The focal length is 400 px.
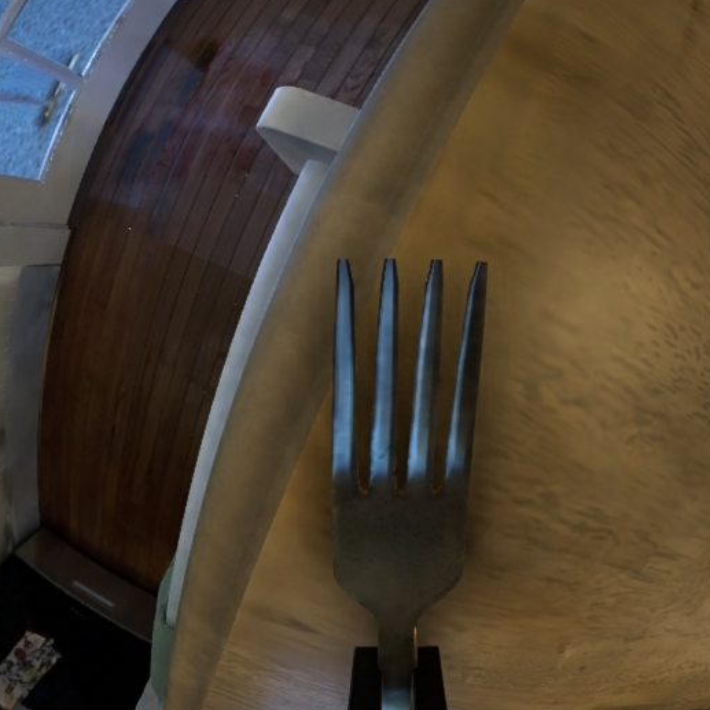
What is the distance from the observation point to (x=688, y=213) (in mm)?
65

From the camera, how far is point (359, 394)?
0.080m

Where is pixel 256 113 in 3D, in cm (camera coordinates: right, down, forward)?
(-27.1, -64.4, 90.7)

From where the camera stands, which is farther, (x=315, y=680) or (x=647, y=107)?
(x=315, y=680)

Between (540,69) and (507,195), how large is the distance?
3.2 centimetres

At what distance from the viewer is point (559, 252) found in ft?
0.232

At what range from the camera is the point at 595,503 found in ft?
0.263

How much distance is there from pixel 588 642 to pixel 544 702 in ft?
0.134

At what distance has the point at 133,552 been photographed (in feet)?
3.990

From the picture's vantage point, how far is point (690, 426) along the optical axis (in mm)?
74

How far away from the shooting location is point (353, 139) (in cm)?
7.6

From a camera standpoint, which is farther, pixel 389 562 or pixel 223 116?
pixel 223 116

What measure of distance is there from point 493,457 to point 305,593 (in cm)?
6.1

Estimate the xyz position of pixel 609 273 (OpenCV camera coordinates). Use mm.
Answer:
(53, -18, 70)

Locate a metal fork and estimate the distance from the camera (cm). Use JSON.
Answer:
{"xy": [396, 550], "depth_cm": 7.3}

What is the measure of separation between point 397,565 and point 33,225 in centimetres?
129.2

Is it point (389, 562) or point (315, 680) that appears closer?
point (389, 562)

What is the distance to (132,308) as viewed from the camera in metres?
1.033
